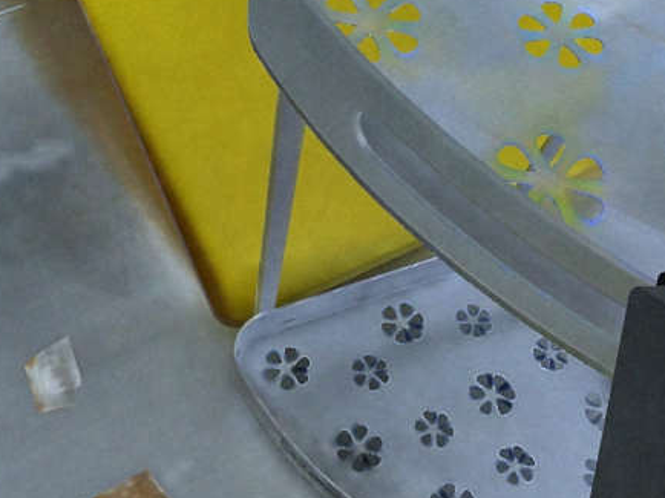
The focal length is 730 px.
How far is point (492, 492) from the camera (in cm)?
42.0
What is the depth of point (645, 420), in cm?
6.1
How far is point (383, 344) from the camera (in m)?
0.45
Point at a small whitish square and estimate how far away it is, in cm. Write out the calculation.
Location: (46, 383)
Edge pixels: (45, 349), (62, 407)
Size in pixels = √((62 - 45)² + (407 - 349)²) = 60 px
Real size ≈ 4.0 cm
Distance = focal length · real size / size in pixels = 730 · 4.0 / 60 = 48.7 cm
